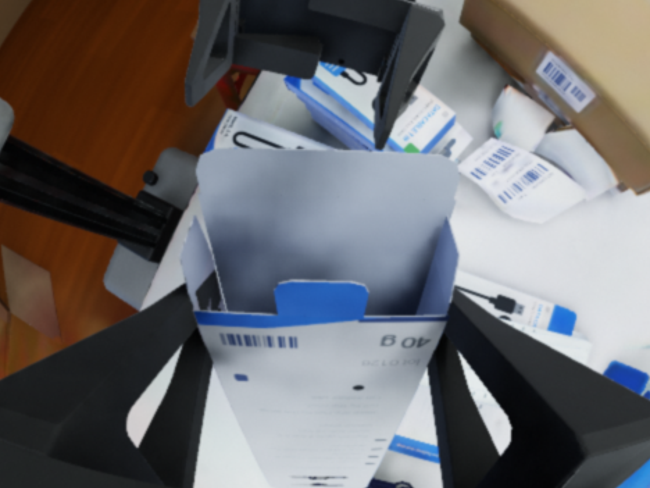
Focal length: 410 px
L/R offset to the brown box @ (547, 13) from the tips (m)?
0.213 meters to the right
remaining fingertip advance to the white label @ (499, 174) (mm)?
279 millimeters
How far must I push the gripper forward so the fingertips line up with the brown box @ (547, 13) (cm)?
29.1 centimeters
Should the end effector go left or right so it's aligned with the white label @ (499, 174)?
Right
